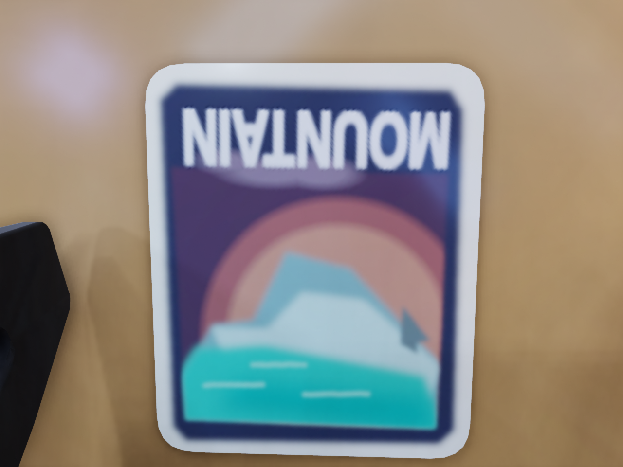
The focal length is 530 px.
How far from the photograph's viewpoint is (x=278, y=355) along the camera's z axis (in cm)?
8.2

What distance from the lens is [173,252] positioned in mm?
80

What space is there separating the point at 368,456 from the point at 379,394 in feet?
0.035

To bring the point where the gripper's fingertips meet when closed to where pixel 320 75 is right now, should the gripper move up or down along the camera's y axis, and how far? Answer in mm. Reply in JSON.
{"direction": "up", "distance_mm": 27}

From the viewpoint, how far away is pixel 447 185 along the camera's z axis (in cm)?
7.9

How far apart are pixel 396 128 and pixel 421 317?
2.9 cm

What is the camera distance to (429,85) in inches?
3.02

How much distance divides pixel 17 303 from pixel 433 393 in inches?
2.37

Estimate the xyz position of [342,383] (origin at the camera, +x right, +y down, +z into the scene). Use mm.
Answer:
(5, 24, 83)

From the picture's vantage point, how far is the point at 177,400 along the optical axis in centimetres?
8.3

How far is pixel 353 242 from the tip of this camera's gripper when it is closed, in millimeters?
7

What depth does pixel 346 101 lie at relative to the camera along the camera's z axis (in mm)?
77

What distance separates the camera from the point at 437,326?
8.2 cm

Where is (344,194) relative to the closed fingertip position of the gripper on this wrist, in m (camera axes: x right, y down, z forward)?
(-0.004, -0.010, 0.006)

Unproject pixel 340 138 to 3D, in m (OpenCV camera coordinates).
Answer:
(0.004, -0.014, 0.078)

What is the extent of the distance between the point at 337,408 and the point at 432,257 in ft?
0.092

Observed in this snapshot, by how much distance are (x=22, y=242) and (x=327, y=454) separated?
0.055 metres

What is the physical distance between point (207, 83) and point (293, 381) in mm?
47

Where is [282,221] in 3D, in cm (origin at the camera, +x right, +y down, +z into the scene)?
(-0.4, -0.2, 8.0)

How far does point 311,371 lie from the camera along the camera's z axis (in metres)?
0.083

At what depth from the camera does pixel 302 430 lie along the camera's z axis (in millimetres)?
84
